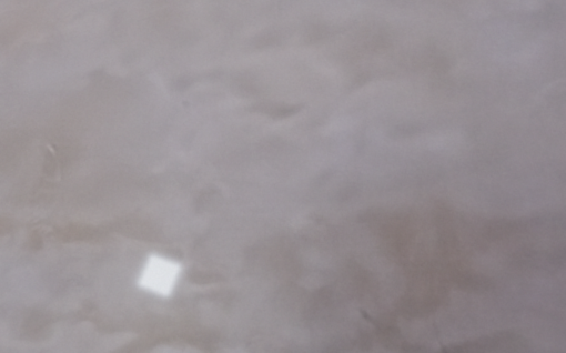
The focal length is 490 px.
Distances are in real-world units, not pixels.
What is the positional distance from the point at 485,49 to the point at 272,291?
127 millimetres

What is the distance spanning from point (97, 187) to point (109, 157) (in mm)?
13

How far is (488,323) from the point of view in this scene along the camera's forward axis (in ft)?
0.55

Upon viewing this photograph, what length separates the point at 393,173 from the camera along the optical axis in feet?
0.61

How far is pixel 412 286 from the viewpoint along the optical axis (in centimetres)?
17.1

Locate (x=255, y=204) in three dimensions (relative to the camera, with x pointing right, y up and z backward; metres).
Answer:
(-0.010, -0.011, -0.181)

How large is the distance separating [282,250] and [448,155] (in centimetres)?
7.1

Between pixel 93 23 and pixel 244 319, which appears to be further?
pixel 93 23

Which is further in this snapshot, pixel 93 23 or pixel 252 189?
pixel 93 23

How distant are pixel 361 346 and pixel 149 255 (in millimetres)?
80

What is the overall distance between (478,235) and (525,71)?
70 millimetres

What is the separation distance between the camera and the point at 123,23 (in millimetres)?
207

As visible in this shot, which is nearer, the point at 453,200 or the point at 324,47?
the point at 453,200

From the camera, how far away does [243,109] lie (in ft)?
0.64

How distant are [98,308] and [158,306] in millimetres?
22

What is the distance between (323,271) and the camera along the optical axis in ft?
0.57

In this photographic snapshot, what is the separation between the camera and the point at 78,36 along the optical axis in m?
0.20

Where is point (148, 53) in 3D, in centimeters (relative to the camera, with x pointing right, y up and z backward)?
(-5.6, 5.1, -20.2)

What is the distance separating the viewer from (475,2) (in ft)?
0.69

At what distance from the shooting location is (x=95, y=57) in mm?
202

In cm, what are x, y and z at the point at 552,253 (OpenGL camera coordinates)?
(9.2, -2.7, -17.6)
